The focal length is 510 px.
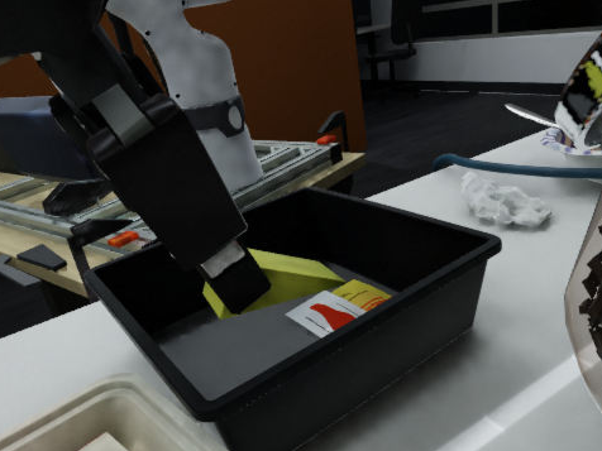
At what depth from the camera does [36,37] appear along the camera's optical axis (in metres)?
0.145

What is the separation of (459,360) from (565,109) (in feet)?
0.436

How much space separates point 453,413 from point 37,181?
1.160m

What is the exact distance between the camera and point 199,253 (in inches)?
6.87

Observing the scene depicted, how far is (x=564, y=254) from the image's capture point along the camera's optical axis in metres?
0.339

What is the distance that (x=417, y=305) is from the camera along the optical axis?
23.6 cm

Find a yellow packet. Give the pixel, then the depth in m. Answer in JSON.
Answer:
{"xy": [359, 289], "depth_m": 0.325}

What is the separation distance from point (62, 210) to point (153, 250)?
60.0 cm

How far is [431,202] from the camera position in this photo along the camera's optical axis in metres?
0.461

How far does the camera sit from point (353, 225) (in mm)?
350

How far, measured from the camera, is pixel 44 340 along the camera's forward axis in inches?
13.52

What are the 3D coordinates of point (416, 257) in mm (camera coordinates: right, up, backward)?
(69, -19, -306)

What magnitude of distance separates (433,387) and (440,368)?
0.015 meters

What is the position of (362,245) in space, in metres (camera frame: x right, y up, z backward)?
(0.041, -0.014, -0.346)

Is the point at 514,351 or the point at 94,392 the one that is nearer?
the point at 94,392

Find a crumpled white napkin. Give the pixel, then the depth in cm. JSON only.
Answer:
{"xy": [502, 200], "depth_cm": 40.0}

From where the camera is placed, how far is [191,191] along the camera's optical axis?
155mm

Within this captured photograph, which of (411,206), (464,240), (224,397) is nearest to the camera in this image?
(224,397)

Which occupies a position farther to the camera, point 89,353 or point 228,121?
point 228,121
